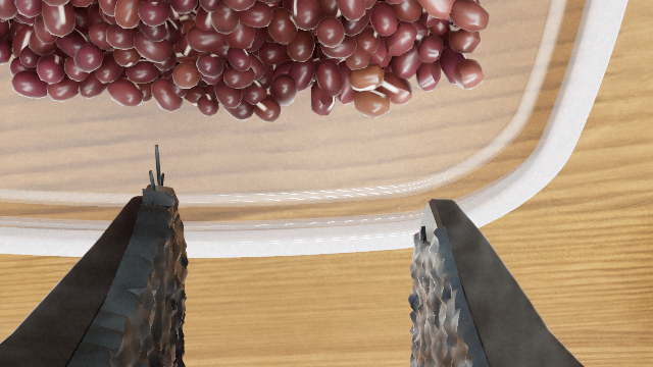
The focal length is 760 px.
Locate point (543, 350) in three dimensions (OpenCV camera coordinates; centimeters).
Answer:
(2.1, 1.6, 7.5)

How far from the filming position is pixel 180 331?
0.103 m

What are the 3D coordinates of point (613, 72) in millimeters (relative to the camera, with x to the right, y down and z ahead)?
(87, -33, 231)

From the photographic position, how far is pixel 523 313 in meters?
0.081

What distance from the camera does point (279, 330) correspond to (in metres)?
0.333

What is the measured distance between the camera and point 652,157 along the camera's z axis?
0.844ft

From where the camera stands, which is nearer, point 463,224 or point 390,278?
point 463,224

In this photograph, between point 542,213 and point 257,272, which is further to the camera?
point 257,272

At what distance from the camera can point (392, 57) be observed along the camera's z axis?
0.183 m

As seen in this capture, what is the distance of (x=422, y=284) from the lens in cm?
10.3

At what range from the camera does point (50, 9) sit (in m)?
0.165

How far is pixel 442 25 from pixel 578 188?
11.8cm

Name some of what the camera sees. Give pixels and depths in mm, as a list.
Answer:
- beans (266,108): 178 mm

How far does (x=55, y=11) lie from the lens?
16.5 cm

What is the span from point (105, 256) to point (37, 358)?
20 mm

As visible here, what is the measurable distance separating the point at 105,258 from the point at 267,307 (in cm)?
23.4

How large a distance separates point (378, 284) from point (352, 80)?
14.8 cm

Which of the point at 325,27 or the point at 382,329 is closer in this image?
the point at 325,27
